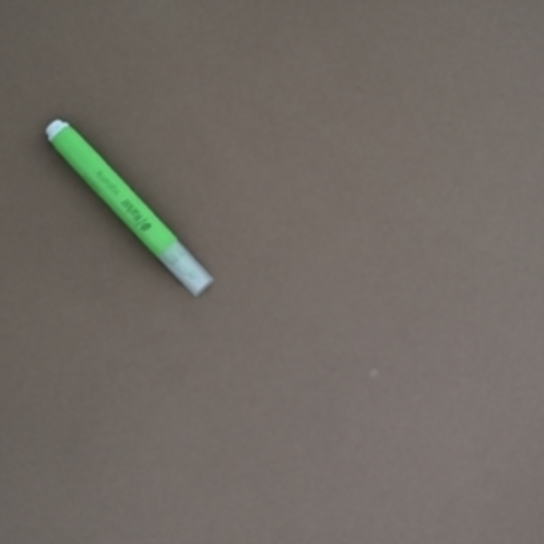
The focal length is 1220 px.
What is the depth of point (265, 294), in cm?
76.8
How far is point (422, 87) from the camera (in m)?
0.802
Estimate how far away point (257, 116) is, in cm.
77.6
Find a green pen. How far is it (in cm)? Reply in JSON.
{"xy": [101, 186], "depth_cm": 73.7}
